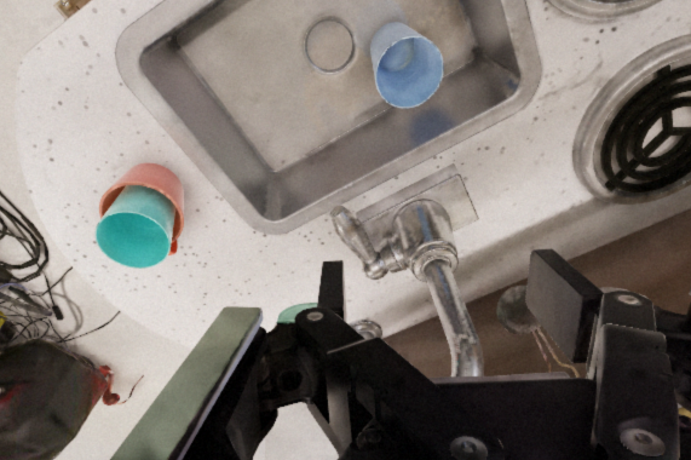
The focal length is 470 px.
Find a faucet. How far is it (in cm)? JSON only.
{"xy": [473, 364], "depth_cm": 27.4}
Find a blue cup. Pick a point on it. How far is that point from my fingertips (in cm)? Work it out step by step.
Where the fingertips would meet: pixel (433, 270), depth ≈ 16.7 cm
Blue cup: pixel (392, 58), depth ≈ 38.0 cm
Forward = object depth - fingertip depth = 38.0 - 16.7 = 21.3 cm
Right of the fingertips ≈ 1.3 cm
Down from the fingertips ≈ -17.5 cm
Total distance = sqrt(forward^2 + right^2 + down^2) = sqrt(21.3^2 + 1.3^2 + (-17.5)^2) = 27.6 cm
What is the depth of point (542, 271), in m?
0.148
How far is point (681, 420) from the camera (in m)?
0.080
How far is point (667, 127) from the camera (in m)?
0.355
